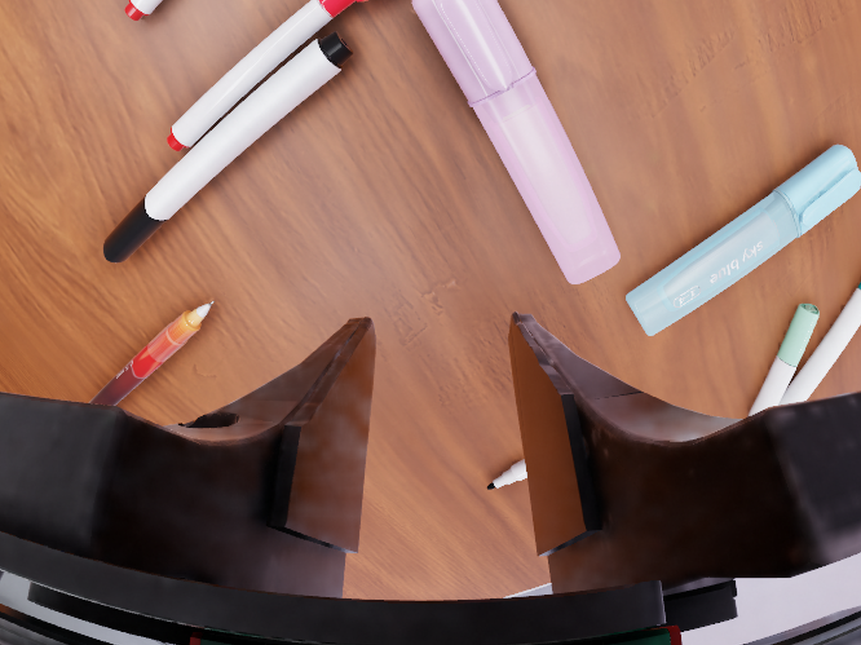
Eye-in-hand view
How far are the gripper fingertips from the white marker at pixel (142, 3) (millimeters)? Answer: Close to 137 mm.
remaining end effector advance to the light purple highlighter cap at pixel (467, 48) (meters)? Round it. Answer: The light purple highlighter cap at pixel (467, 48) is 0.06 m ahead.
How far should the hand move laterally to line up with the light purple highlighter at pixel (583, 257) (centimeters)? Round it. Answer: 5 cm right to line up with the light purple highlighter at pixel (583, 257).
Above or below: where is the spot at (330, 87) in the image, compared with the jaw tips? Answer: In the image, the spot at (330, 87) is above the jaw tips.
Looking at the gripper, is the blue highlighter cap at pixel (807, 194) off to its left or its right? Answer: Right!
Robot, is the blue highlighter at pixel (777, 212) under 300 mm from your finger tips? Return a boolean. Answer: true
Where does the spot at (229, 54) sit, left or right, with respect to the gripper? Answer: My answer: left.
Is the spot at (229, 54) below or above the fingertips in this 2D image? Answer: The spot at (229, 54) appears above the fingertips in the 2D image.
